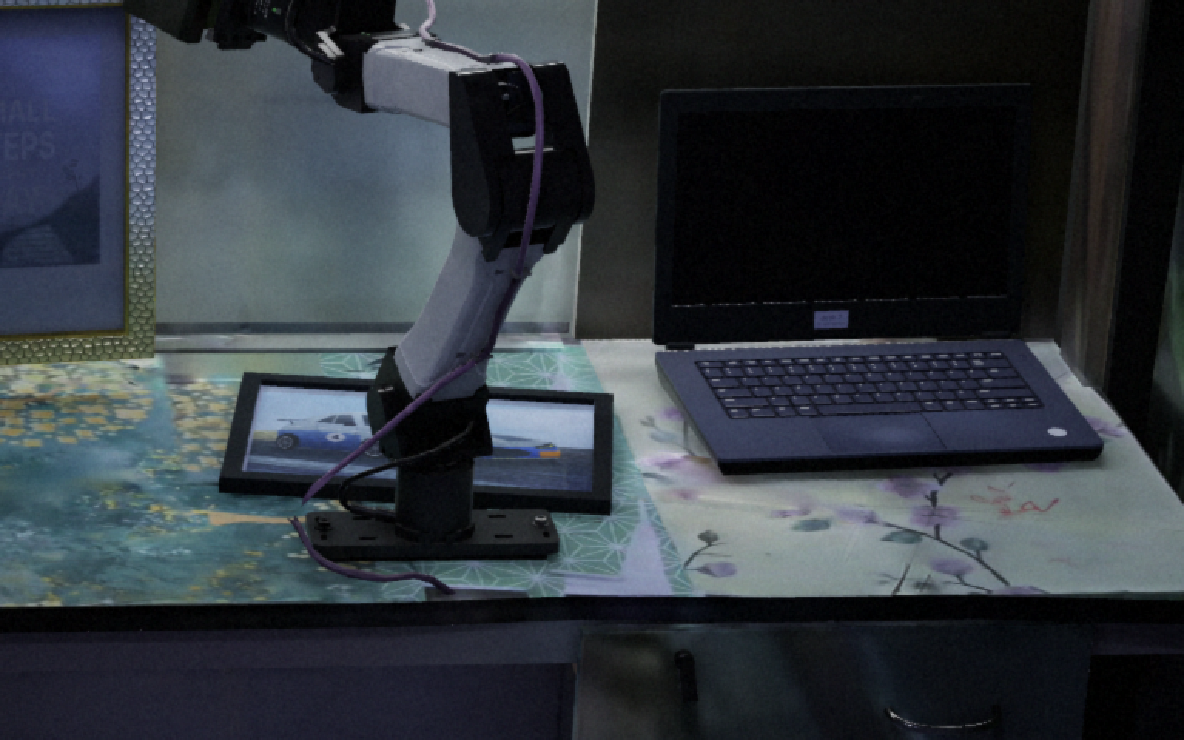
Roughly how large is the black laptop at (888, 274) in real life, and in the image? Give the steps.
True size ~ 34.4 cm
Edge pixels: (653, 284), (1023, 269)
Size in pixels = sqrt((1023 - 653)**2 + (284 - 269)**2) = 370 px
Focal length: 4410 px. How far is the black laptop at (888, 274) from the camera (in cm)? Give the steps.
Depth = focal length * true size / size in pixels = 4410 * 34.4 / 370 = 410.0 cm
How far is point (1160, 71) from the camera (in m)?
3.862
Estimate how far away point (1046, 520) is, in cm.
368.3
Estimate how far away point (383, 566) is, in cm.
351.3
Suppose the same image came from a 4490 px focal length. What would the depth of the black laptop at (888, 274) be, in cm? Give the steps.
Depth = focal length * true size / size in pixels = 4490 * 34.4 / 370 = 417.4 cm
